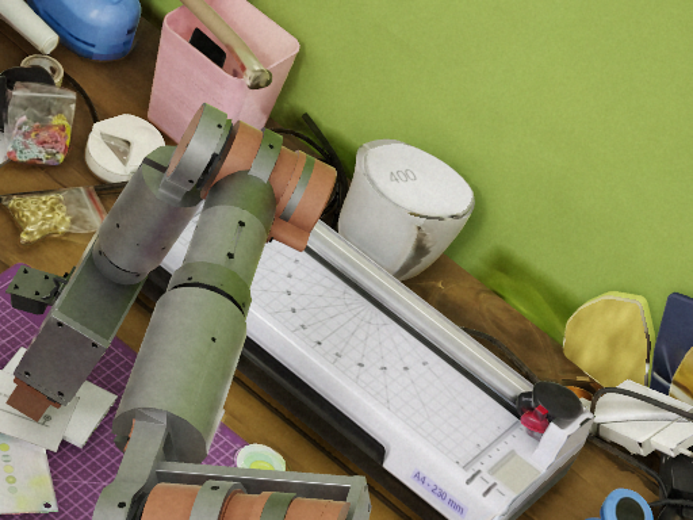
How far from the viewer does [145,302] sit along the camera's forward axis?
6.562 feet

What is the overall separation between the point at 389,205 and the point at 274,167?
1.178ft

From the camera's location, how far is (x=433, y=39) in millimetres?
2016

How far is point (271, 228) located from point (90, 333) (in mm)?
162

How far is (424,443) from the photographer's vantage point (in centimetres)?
188.6

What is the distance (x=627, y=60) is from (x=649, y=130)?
5.6 centimetres

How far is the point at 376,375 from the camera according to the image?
6.295ft

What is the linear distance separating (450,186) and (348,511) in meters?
0.615

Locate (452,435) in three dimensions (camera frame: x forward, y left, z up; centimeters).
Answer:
(189.6, -7.8, -12.8)

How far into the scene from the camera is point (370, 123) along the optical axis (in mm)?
2105

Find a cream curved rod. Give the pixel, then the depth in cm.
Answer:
[255,72], 203.5 cm

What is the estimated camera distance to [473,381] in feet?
6.361

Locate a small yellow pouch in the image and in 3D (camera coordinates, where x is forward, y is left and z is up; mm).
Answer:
(615, 354), at (2030, -210, -74)

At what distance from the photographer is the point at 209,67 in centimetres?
205.7

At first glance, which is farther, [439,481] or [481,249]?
[481,249]

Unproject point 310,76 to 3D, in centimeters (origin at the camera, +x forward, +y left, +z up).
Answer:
(212.6, 2.9, 15.0)

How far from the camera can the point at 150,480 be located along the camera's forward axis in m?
1.478

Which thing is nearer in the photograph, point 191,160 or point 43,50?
point 191,160

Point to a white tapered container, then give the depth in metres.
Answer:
[397, 232], 2.024 metres

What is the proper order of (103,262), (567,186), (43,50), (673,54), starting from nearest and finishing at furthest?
(103,262)
(673,54)
(567,186)
(43,50)
